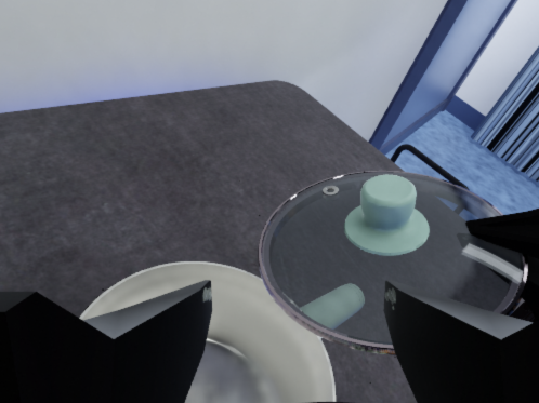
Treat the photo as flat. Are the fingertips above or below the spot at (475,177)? below
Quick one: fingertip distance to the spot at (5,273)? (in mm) approximately 372 mm
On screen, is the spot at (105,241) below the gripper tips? no
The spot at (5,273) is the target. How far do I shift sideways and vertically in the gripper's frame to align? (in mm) left by 264 mm, then down by 83 mm
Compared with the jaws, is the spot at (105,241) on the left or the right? left
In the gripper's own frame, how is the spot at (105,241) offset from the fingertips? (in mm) left by 198 mm, then down by 70 mm, then forward by 314 mm
